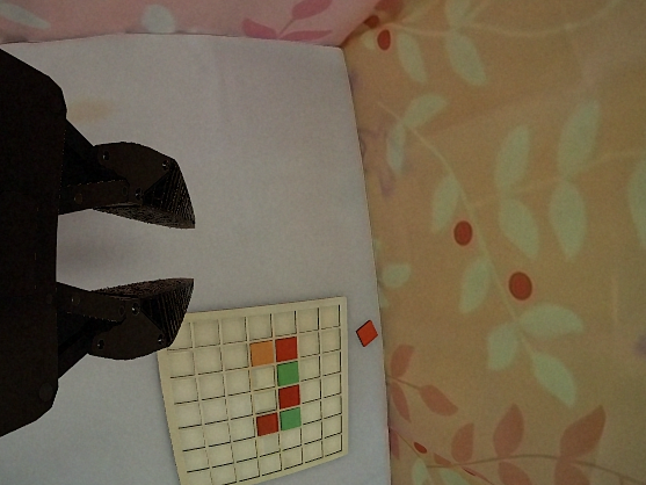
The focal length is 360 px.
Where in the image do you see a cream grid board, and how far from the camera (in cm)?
[204,422], 33.0 cm

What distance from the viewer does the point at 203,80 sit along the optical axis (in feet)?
1.116

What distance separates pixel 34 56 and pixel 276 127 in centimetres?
28.3

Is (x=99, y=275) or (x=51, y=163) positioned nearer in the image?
(x=51, y=163)

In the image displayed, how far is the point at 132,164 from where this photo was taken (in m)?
0.118

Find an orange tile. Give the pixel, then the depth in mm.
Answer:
(266, 355), 365 mm

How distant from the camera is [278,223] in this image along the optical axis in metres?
0.384

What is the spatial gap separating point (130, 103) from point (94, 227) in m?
0.127

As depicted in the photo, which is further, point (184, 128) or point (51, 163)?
point (184, 128)

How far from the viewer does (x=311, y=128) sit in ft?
1.334

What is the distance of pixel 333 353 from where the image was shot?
16.15 inches

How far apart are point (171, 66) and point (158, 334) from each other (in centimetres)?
30.3

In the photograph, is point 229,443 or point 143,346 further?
point 229,443

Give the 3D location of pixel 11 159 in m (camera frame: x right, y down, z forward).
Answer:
(-0.063, -0.017, 0.052)

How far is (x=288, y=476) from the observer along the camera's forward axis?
380 mm

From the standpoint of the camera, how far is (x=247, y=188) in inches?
14.40

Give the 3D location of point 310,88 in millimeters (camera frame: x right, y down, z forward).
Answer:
(-14, -186, 407)

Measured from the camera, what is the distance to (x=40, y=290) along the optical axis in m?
0.062

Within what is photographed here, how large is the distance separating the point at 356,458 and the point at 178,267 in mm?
352
